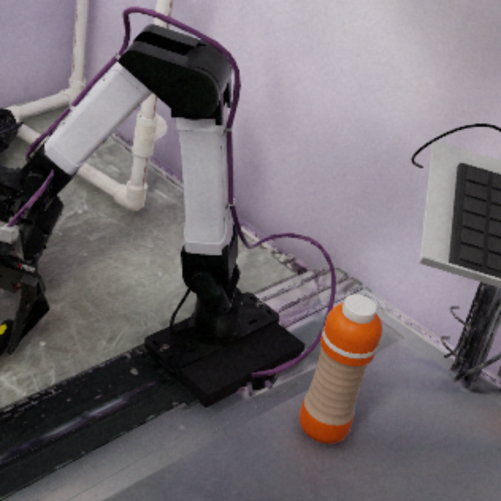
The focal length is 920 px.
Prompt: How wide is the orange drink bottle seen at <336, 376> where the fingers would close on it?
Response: Roughly 0.057 m.

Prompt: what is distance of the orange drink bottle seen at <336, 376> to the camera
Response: It's roughly 1.089 m from the lens.

